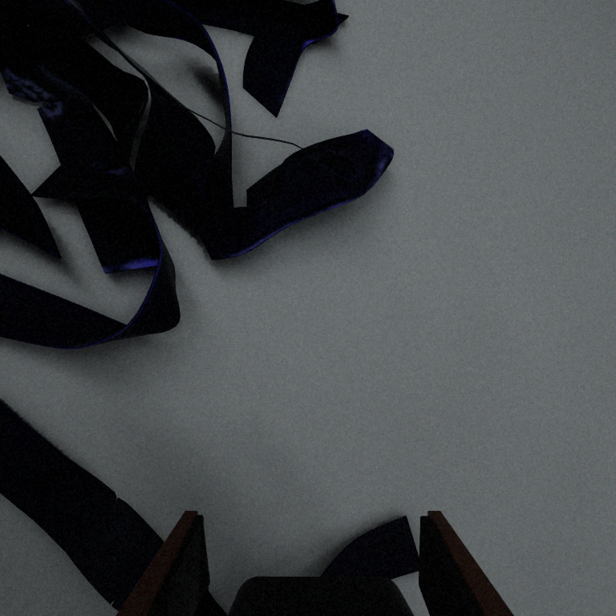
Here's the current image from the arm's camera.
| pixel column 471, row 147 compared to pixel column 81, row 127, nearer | Pixel column 81, row 127. |
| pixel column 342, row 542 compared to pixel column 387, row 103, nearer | Pixel column 342, row 542. |
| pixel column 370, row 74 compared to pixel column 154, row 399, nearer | Pixel column 154, row 399. |
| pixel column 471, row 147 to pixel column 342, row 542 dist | 338mm. |
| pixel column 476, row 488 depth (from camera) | 254mm. |
